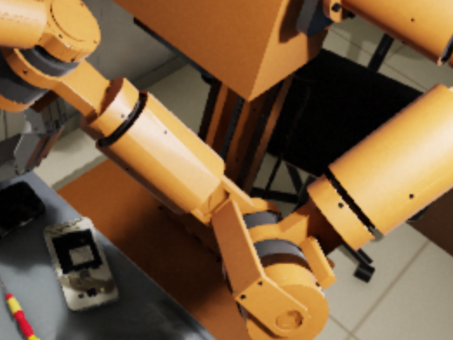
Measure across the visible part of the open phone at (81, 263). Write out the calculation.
Real size ~ 7.2 cm
Endpoints: (55, 272), (104, 256)
Size in the image = sqrt((104 - 55)**2 + (272 - 256)**2) = 52 px
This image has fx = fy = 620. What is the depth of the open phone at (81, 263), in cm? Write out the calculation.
Depth = focal length * real size / size in the image = 620 * 7.2 / 52 = 85.8 cm
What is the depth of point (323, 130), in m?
1.42
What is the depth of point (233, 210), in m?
0.61
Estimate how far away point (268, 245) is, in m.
0.57
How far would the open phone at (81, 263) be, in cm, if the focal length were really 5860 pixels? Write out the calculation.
Depth = focal length * real size / size in the image = 5860 * 7.2 / 52 = 811.4 cm
